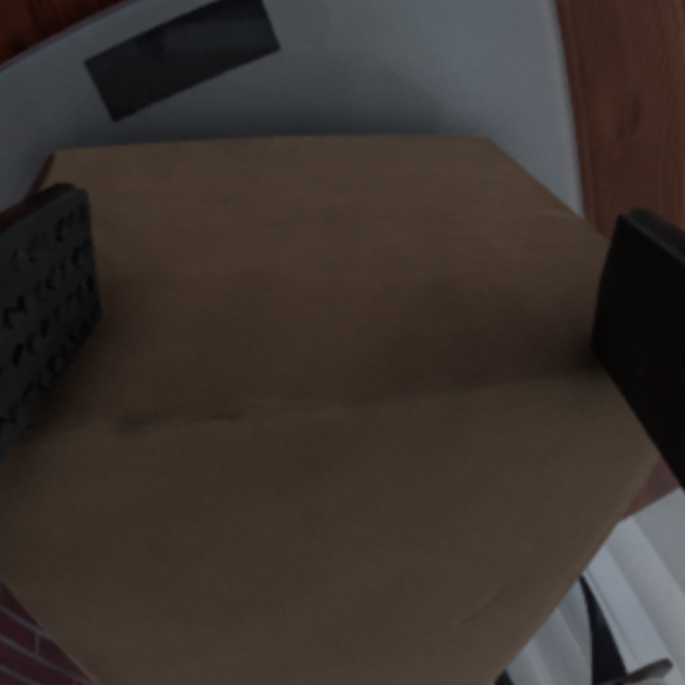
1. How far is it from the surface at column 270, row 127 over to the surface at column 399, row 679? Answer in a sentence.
The actual distance between the surface at column 270, row 127 and the surface at column 399, row 679 is close to 192mm.
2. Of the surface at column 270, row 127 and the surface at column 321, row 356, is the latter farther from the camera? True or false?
false
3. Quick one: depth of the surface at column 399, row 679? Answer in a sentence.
Relative to the camera, the surface at column 399, row 679 sits at a depth of 174mm.
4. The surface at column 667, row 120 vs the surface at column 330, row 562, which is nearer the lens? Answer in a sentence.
Out of the surface at column 667, row 120 and the surface at column 330, row 562, closest to the camera is the surface at column 330, row 562.
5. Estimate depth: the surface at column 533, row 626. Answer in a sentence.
The camera is separated from the surface at column 533, row 626 by 172mm.
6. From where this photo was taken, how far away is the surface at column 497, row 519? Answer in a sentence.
The surface at column 497, row 519 is at a depth of 110mm.
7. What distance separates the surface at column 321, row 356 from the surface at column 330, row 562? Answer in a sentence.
The surface at column 330, row 562 lies at a distance from the surface at column 321, row 356 of about 43mm.
